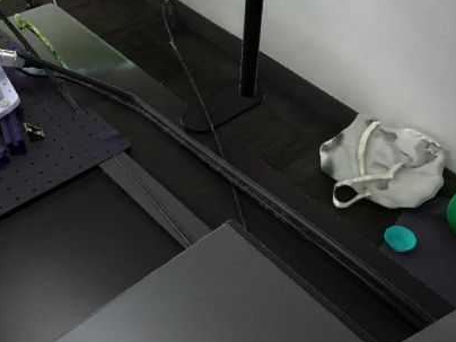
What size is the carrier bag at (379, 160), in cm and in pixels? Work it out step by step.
Real span ≈ 41.5 cm
Edges: (320, 159), (446, 162)
Apparent span = sqrt((446 - 320)^2 + (162 - 159)^2) = 126 px
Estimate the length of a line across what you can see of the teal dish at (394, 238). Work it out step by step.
Real span ≈ 9.0 cm
Edges: (385, 238), (415, 238)
Apparent span = 415 - 385 = 30 px
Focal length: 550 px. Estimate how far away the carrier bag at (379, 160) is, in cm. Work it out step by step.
Depth = focal length * real span / apparent span = 550 * 41.5 / 126 = 181.2 cm
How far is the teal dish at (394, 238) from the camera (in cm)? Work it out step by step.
Depth = focal length * real span / apparent span = 550 * 9.0 / 30 = 165.0 cm
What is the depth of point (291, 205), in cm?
78.2
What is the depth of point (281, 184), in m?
0.811
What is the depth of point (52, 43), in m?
1.065
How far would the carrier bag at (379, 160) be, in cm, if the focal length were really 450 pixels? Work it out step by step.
Depth = focal length * real span / apparent span = 450 * 41.5 / 126 = 148.2 cm
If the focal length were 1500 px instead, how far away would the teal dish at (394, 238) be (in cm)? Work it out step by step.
Depth = focal length * real span / apparent span = 1500 * 9.0 / 30 = 450.0 cm
